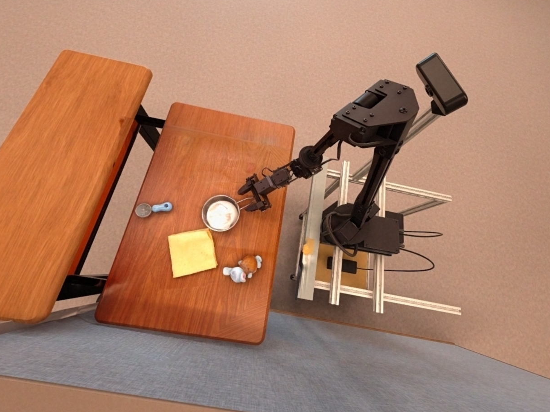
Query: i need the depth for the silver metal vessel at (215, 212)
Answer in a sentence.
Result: In camera coordinates, the silver metal vessel at (215, 212) has a depth of 0.58 m.
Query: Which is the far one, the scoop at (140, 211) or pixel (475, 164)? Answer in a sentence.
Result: Of the scoop at (140, 211) and pixel (475, 164), the more remote from the camera is pixel (475, 164).
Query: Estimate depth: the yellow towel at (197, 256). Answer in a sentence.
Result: The estimated depth of the yellow towel at (197, 256) from the camera is 0.53 m.
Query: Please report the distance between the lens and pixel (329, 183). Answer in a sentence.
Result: From the lens, pixel (329, 183) is about 1.36 m away.
